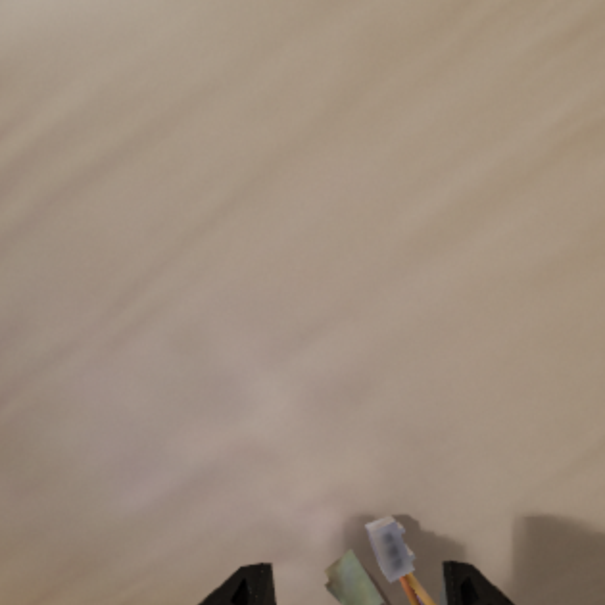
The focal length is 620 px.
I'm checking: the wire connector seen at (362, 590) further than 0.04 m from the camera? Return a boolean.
True

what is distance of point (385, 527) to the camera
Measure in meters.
0.106

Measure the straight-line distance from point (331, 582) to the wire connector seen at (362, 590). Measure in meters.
0.005

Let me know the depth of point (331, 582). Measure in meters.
0.096

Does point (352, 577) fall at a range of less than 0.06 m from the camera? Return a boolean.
False

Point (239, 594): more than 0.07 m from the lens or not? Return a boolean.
True

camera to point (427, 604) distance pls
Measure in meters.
0.116

